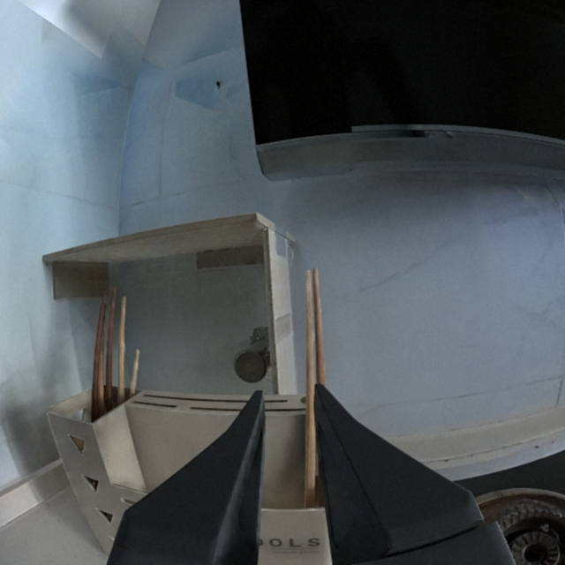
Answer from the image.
<question>Point (x=150, y=474) is it farther from camera than the long light brown chopstick at (x=121, y=397)?</question>
<answer>no</answer>
<question>Let me know whether the red brown chopstick at (x=95, y=414) is farther from the camera than 38 centimetres.</question>
<answer>no</answer>
<question>What's the distance to point (x=460, y=95) from the camera position, in centimeters?</question>
<answer>roughly 20.7 centimetres</answer>
<question>If I drew a straight line from the long light brown chopstick at (x=121, y=397) to the red brown chopstick at (x=95, y=414), how long would it be, in centimeters?</question>
<answer>roughly 3.3 centimetres</answer>
<question>Of point (x=322, y=516) and point (x=280, y=26), which one is farther from the camera?</question>
<answer>point (x=280, y=26)</answer>
